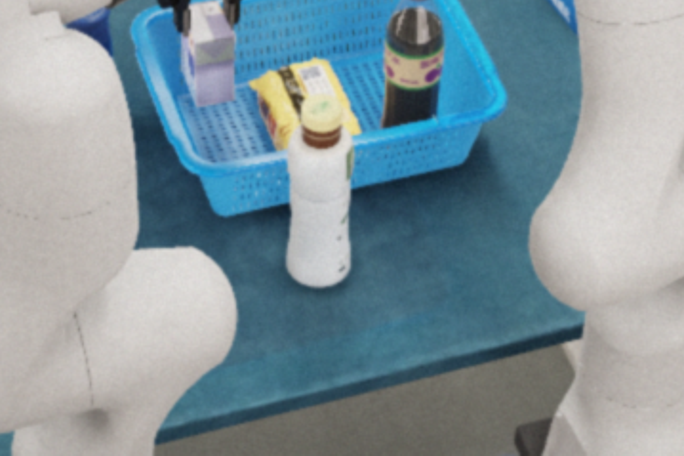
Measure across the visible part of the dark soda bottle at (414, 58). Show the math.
True span: about 6.1 cm
Edges: (385, 56), (443, 60)
Span in the image = sqrt((443 - 385)^2 + (60 - 56)^2) = 58 px
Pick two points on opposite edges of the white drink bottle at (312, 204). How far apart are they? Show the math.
True span: about 5.5 cm
Edges: (291, 204), (348, 205)
Span in the image = sqrt((348 - 291)^2 + (205 - 204)^2) = 57 px
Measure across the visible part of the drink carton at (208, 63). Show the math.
True span: about 10.9 cm
Edges: (208, 0), (208, 104)
Span in the image = 104 - 0 = 104 px
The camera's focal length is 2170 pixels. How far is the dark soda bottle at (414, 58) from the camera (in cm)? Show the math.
Distance from the camera = focal length * true span / span in the image = 2170 * 6.1 / 58 = 228.2 cm
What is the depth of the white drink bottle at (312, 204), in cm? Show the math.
Distance from the camera = focal length * true span / span in the image = 2170 * 5.5 / 57 = 209.4 cm
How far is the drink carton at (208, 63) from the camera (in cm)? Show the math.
Distance from the camera = focal length * true span / span in the image = 2170 * 10.9 / 104 = 227.4 cm
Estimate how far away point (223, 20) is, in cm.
224.6
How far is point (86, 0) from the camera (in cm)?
148.7
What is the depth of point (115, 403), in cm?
165.2
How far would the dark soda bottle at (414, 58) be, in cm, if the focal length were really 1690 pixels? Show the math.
Distance from the camera = focal length * true span / span in the image = 1690 * 6.1 / 58 = 177.7 cm
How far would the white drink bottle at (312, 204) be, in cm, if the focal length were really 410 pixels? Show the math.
Distance from the camera = focal length * true span / span in the image = 410 * 5.5 / 57 = 39.6 cm
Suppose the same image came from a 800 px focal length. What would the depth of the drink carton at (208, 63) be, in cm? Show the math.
Distance from the camera = focal length * true span / span in the image = 800 * 10.9 / 104 = 83.8 cm
